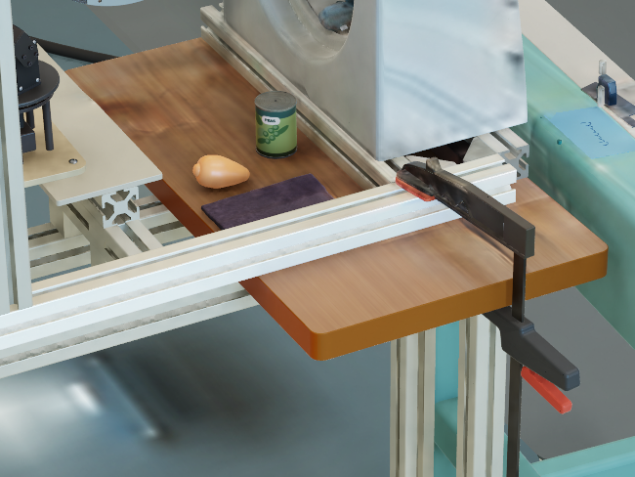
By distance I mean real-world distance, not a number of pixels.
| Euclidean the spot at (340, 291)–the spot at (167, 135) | 0.35 m |
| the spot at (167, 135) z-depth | 2.89 m |
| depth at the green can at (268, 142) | 2.83 m |
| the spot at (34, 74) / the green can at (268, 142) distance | 0.31 m |
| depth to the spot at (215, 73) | 3.00 m |
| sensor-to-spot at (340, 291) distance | 2.63 m |
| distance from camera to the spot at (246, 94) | 2.96 m |
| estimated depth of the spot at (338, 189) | 2.79 m |
